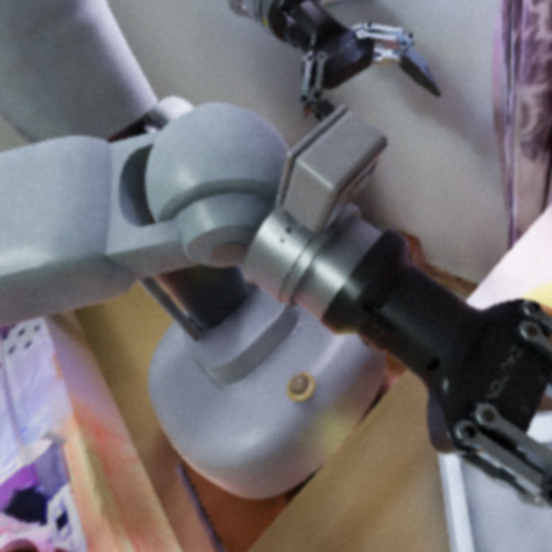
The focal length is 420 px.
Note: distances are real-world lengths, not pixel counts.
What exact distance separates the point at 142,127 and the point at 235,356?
20.14 inches

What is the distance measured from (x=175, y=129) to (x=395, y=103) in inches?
30.99

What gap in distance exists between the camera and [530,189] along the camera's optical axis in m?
0.55

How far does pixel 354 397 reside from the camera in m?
0.95

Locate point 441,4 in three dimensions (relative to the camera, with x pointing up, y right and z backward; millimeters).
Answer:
(465, 281, -629)

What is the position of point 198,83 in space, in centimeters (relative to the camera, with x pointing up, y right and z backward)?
(80.6, -30.0, -162.9)

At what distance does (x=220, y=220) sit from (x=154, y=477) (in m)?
1.25

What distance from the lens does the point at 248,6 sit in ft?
1.47

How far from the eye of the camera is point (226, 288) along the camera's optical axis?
2.929ft

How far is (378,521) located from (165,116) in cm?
58.2

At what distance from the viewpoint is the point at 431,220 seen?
109.0 centimetres

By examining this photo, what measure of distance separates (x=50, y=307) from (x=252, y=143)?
16.5 cm

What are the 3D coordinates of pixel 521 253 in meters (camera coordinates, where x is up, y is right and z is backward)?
(0.030, 0.259, -0.420)

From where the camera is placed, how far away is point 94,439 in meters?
1.16

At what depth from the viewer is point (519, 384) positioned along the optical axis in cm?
21.2

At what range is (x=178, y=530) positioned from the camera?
115.9 centimetres

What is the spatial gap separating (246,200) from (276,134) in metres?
0.05

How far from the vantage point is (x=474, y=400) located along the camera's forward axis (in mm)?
208
